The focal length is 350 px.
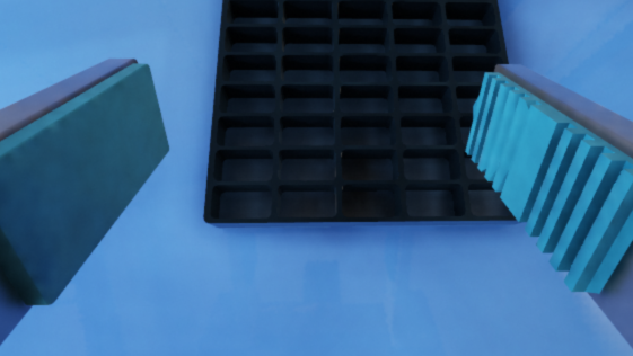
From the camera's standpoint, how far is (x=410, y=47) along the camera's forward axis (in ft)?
0.465

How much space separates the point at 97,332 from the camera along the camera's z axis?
0.118 metres

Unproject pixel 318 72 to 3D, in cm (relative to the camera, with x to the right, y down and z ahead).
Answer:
(0.1, -4.2, 13.9)

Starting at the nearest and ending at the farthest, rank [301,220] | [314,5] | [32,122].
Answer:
[32,122] < [301,220] < [314,5]

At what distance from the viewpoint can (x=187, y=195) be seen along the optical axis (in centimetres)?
13.0

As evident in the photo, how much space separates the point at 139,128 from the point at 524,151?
75mm

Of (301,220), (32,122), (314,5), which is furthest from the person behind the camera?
(314,5)

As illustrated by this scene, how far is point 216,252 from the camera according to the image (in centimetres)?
12.4

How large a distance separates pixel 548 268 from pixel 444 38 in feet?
0.301

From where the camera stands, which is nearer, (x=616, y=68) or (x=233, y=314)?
(x=233, y=314)

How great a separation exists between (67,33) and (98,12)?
0.049 feet

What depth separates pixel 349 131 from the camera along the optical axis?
132 millimetres

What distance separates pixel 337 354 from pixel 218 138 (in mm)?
82

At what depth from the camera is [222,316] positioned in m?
0.118

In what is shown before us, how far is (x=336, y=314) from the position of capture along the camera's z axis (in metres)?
0.118

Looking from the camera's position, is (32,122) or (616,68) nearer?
(32,122)

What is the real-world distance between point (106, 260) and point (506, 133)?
12.7cm

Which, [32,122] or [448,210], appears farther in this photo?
[448,210]

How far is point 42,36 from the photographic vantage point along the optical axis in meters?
0.148

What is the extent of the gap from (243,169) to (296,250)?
0.114 ft

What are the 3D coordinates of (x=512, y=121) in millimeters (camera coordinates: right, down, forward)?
(38, -11, 66)

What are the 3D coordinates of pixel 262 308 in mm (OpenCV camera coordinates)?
(-18, 43, 119)

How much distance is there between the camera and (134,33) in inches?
5.84
